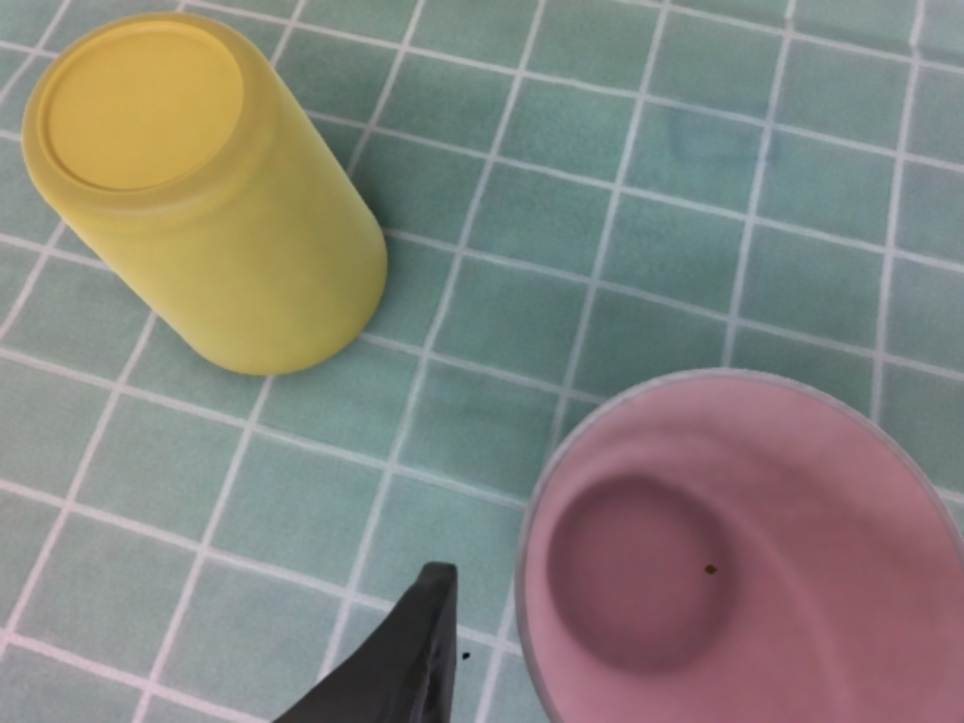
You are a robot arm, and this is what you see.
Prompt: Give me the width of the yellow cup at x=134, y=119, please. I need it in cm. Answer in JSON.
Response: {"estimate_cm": 5.9}

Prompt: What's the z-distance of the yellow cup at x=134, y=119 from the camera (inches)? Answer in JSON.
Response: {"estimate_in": 5.1}

